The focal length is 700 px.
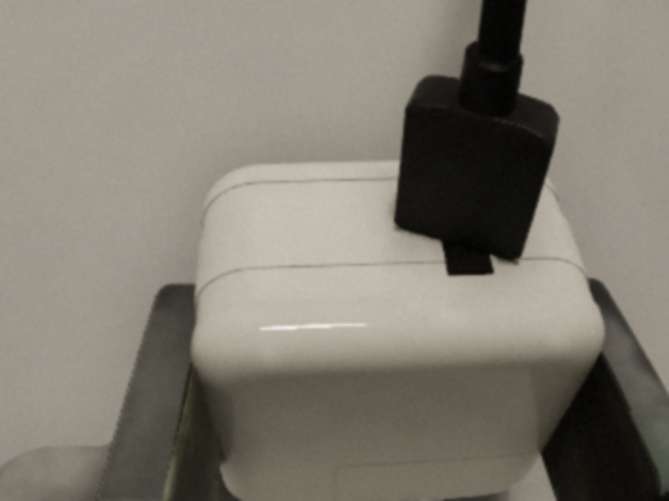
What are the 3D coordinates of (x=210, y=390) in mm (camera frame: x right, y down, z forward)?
(-13, 14, 70)

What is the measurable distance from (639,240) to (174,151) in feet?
0.291

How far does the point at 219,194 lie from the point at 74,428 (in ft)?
0.208

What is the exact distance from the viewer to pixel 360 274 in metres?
0.070

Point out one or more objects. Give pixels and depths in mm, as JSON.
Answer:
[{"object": "white power adapter", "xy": [381, 311], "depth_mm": 67}]

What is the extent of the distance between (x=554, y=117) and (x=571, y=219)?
6.9 centimetres

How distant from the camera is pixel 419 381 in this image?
0.229 ft

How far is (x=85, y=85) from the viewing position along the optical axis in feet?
0.369

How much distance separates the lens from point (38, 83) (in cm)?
11.1

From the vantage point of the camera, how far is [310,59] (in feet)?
0.384

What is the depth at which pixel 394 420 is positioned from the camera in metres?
0.076

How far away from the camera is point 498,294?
0.069 meters

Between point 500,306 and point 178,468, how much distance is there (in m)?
0.034

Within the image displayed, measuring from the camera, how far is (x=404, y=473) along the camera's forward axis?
88 millimetres

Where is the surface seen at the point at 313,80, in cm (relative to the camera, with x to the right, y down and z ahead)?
(-0.3, -2.9, 11.7)
